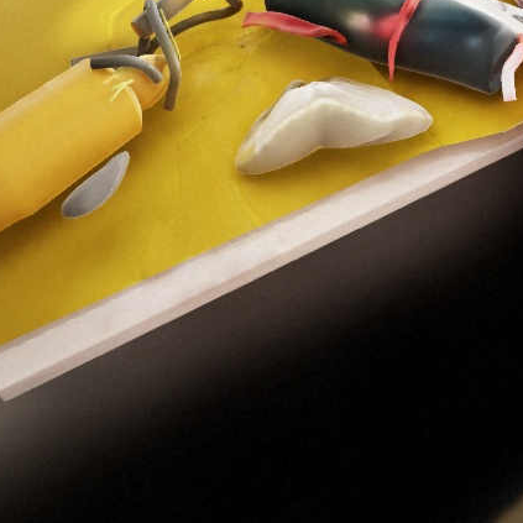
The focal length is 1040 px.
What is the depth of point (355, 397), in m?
0.86
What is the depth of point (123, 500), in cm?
78.6
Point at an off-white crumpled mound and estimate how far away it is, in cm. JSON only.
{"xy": [324, 126], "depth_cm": 73.1}
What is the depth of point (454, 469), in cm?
101.2
